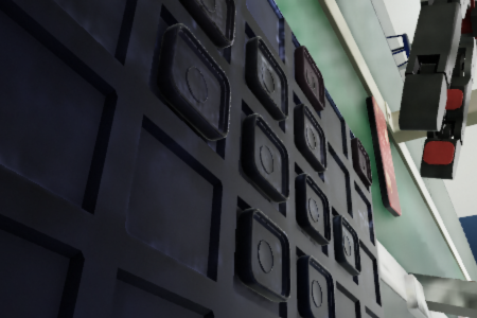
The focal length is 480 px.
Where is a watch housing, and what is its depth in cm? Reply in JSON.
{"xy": [318, 211], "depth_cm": 34.3}
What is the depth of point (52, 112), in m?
0.148
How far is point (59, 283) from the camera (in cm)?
13.8
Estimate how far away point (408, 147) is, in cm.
103.6
